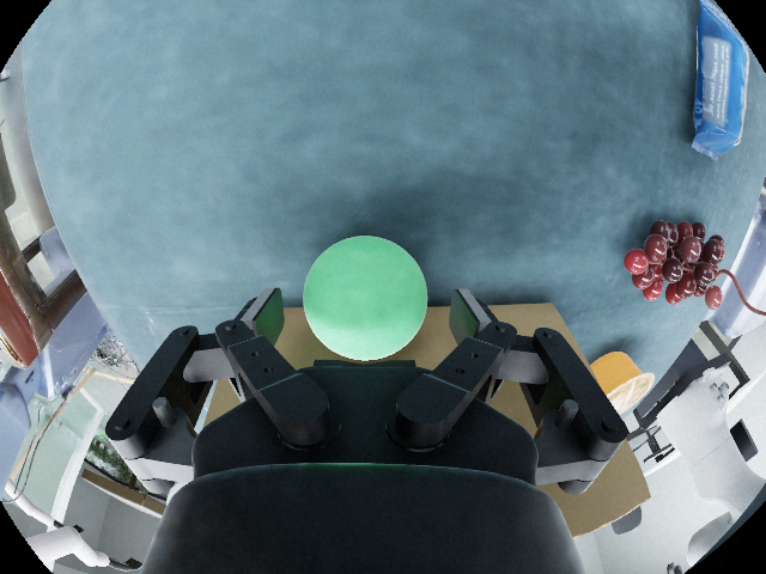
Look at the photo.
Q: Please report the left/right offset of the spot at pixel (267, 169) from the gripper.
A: Left 51 millimetres.
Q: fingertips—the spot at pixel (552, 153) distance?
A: ~133 millimetres.
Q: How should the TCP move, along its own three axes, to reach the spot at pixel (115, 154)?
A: Left 157 millimetres / up 95 millimetres / forward 9 millimetres.
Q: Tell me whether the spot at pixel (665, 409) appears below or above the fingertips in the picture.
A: Below.
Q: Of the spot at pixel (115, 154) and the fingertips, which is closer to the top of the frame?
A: The spot at pixel (115, 154).
